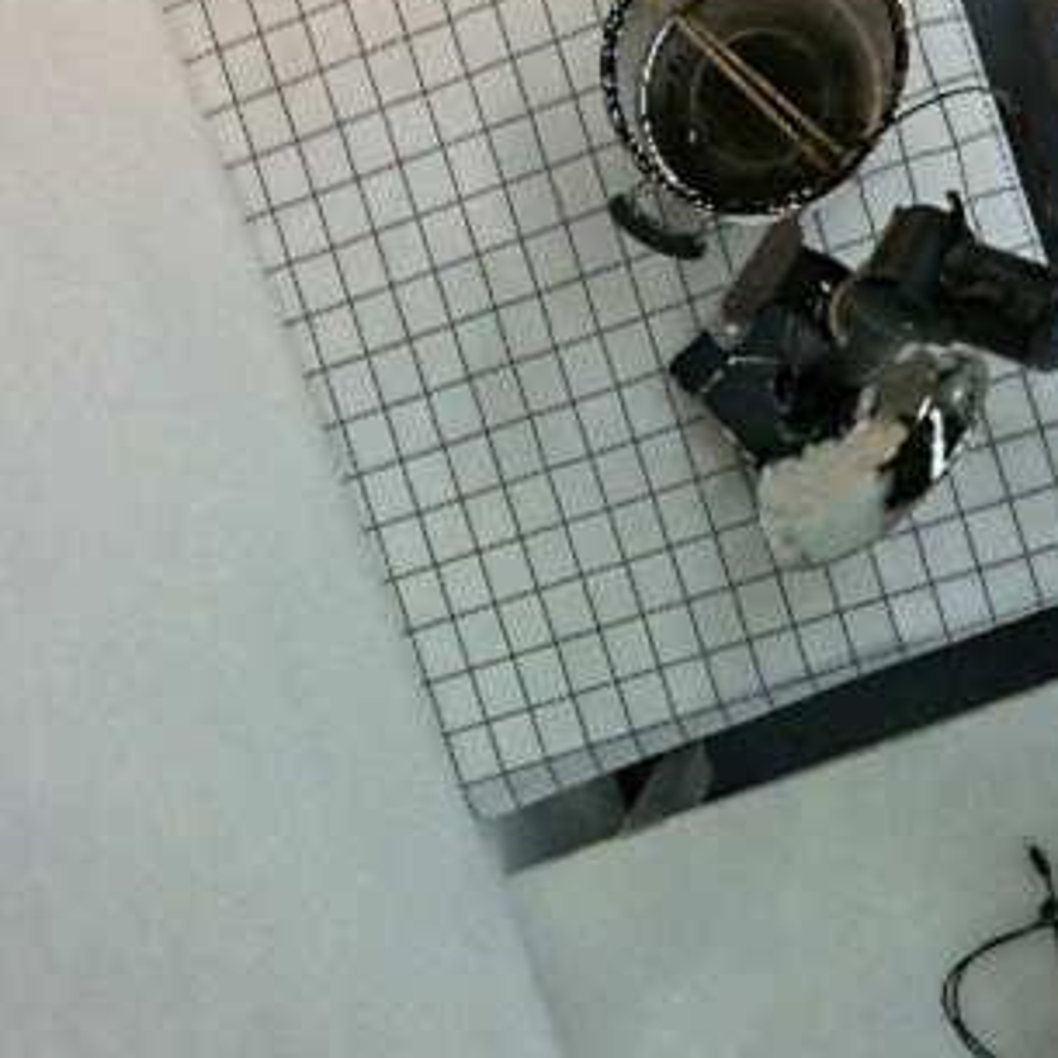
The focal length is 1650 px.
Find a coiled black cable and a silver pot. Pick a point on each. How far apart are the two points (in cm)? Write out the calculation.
Coiled black cable: at (1049, 903), depth ≈ 135.4 cm
Silver pot: at (830, 67), depth ≈ 132.5 cm
Gap across the image ≈ 70.0 cm
Depth gap = 135.4 - 132.5 = 2.9 cm
Distance = sqrt(gap across the image^2 + depth gap^2) = sqrt(70.0^2 + 2.9^2) = 70.1 cm
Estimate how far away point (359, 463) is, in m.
1.42
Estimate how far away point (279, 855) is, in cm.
100.4
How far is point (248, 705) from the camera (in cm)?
104.0
